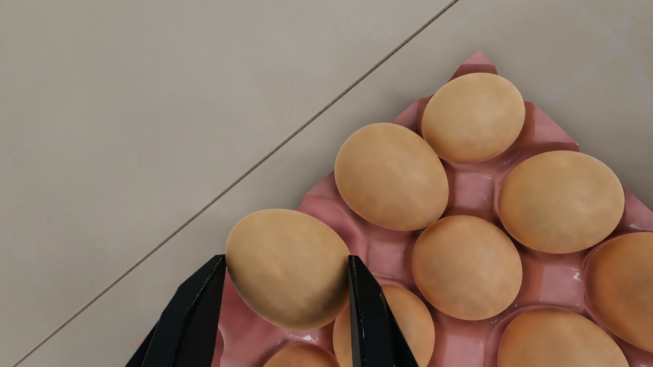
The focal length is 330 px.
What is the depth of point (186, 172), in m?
0.227
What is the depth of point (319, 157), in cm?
20.3
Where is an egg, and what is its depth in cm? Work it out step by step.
Pixel: (309, 264)
Edge pixels: (227, 268), (348, 271)
Size in pixels = sqrt((348 - 227)^2 + (271 - 268)^2) = 121 px
Actual size: about 4.3 cm
Distance = focal length * actual size / size in pixels = 330 * 4.3 / 121 = 11.7 cm
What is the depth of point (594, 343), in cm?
11.2
